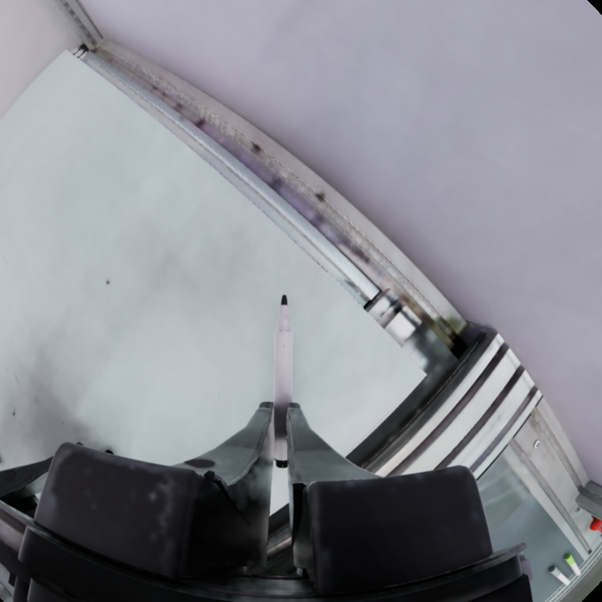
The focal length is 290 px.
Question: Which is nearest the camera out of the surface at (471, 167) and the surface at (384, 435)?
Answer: surface at (471, 167)

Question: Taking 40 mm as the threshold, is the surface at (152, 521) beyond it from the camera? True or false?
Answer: false

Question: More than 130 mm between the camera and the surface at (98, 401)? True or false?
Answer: true

